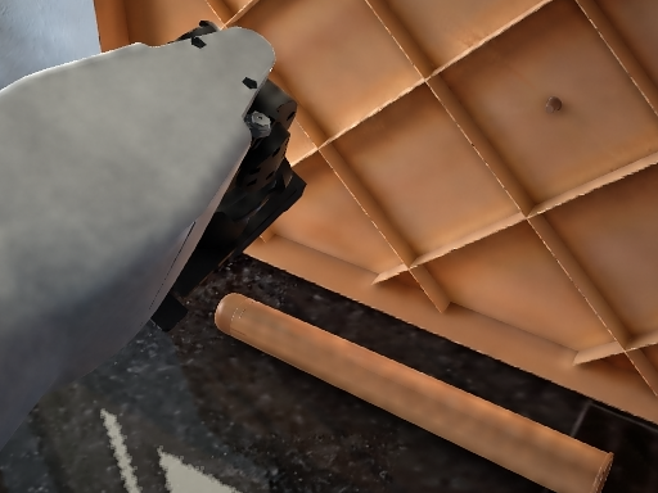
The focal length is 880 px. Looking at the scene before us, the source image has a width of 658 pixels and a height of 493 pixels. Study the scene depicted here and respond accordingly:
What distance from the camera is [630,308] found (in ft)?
2.256

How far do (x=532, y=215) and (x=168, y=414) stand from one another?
33.1cm

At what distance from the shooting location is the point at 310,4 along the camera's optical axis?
0.698 meters

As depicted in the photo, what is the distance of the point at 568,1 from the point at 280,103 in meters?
0.268

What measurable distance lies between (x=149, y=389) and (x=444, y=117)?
0.331 metres

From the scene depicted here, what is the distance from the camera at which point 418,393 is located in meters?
0.677

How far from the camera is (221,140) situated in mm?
361

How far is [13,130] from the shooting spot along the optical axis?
1.045ft

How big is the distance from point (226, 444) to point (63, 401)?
149mm

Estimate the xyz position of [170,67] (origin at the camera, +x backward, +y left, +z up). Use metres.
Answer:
(-0.374, 0.068, 0.077)

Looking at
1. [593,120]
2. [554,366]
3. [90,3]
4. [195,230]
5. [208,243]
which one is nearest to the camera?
[195,230]

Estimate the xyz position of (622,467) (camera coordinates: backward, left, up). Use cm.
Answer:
(-66.7, -21.9, -16.5)

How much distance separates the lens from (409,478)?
667 mm

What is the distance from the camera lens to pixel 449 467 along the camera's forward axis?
672 mm

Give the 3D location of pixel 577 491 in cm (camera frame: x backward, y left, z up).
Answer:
(-62.2, -17.3, -17.1)

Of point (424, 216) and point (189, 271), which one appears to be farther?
point (424, 216)

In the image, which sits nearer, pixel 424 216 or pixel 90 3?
pixel 424 216

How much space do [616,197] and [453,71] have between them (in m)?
0.151

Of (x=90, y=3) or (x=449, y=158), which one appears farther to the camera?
(x=90, y=3)

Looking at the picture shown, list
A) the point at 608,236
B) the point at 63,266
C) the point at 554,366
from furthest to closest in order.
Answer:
1. the point at 554,366
2. the point at 608,236
3. the point at 63,266

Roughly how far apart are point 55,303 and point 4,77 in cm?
83.0

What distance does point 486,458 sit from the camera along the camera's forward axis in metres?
0.677

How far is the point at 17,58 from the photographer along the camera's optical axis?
3.284 feet
